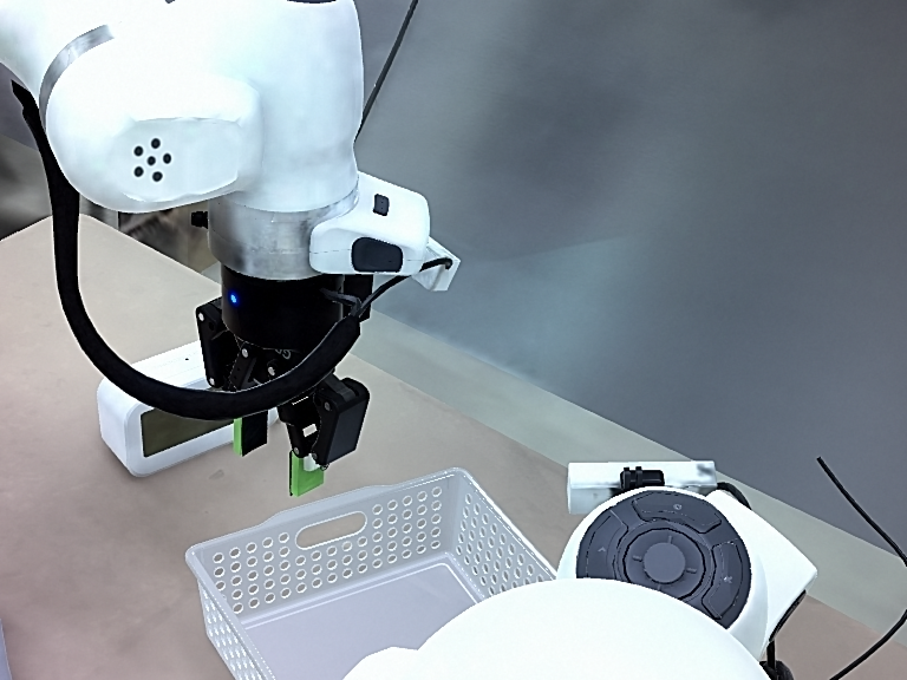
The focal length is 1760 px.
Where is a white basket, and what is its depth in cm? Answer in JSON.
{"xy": [400, 618], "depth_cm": 123.2}
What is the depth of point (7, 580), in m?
1.239
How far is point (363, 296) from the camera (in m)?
1.100
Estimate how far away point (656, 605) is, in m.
0.404
